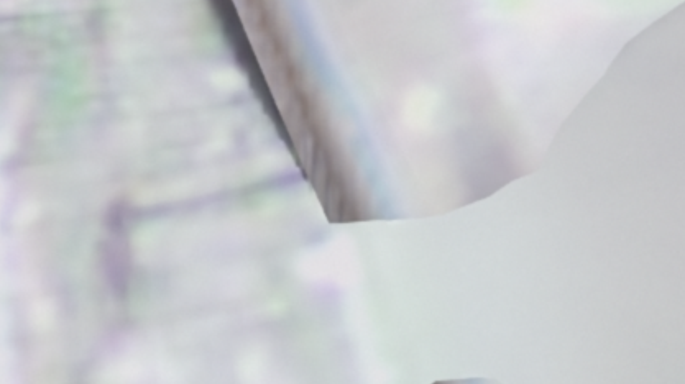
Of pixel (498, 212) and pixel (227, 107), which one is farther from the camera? Pixel (227, 107)
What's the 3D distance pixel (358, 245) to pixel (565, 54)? 0.036 meters
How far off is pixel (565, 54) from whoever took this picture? 0.143 meters
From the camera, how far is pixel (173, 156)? 0.152 meters
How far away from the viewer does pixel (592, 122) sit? 0.137 meters
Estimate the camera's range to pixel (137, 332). 0.132 meters
